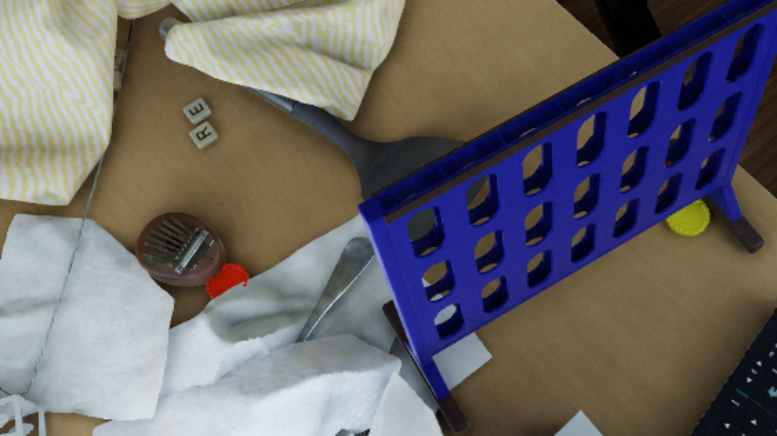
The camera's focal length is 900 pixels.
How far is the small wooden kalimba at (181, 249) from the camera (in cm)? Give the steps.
True size ≈ 5.5 cm
Edges: (154, 277), (206, 225)
Size in the image = √((206 - 154)² + (277 - 225)²) = 74 px
Depth = focal length · true size / size in the image = 900 · 5.5 / 74 = 66.9 cm
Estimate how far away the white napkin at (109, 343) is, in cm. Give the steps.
True size ≈ 11.7 cm
Edges: (84, 415), (139, 263)
Size in the image = √((139 - 84)² + (415 - 263)²) = 162 px
Depth = focal length · true size / size in the image = 900 · 11.7 / 162 = 65.0 cm
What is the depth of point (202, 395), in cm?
62.3
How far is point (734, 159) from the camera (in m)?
0.619
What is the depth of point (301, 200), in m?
0.718
